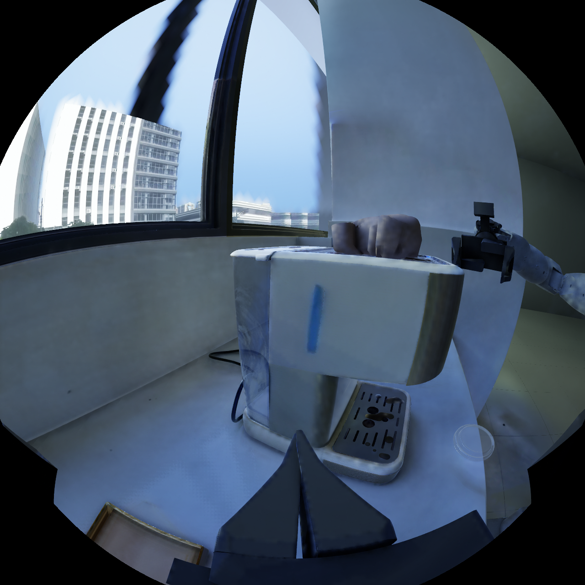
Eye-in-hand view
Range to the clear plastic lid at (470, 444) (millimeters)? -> About 212 mm.
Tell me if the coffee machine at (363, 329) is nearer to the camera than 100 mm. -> No
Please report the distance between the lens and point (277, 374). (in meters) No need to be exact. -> It's about 0.24 m away.
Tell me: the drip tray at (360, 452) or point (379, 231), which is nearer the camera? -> The nearer one is point (379, 231).
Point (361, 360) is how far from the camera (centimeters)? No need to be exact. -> Estimated at 18 cm.
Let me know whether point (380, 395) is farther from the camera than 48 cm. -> No
